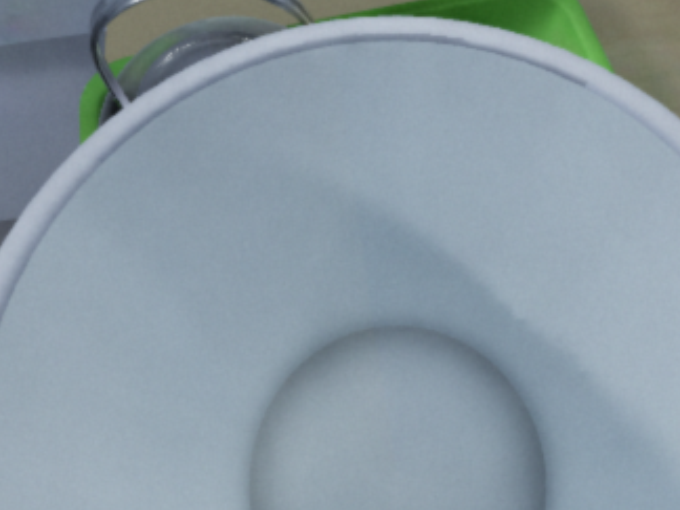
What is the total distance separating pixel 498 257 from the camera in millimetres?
108

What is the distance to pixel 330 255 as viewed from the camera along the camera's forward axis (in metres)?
0.12

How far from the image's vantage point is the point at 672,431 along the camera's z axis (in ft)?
0.27

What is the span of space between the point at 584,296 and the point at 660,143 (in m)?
0.03

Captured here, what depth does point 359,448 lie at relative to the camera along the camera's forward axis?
13.8 cm

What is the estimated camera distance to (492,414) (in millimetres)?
138

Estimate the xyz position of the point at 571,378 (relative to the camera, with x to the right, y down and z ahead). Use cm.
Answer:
(3.5, 1.9, 11.3)

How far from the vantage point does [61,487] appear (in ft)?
0.25

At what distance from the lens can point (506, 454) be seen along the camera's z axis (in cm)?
13.6

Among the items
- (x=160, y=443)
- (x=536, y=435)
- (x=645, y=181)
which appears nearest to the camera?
(x=645, y=181)

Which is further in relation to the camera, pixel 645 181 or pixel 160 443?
pixel 160 443

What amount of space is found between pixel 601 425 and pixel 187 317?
0.06 m

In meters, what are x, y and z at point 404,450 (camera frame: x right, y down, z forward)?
(0.012, 0.035, 0.138)

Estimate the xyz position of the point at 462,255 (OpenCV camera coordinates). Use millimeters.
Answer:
(19, 0, 113)

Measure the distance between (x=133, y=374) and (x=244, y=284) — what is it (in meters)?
0.02

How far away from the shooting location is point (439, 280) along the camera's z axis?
0.12 metres

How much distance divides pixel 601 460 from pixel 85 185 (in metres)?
0.08

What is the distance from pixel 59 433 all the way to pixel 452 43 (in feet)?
0.18

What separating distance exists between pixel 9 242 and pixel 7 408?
0.01 metres

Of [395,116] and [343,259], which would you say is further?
[343,259]

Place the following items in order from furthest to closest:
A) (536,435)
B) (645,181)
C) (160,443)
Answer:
(536,435) > (160,443) > (645,181)

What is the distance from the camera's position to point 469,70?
7.6 cm

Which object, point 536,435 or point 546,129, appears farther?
point 536,435
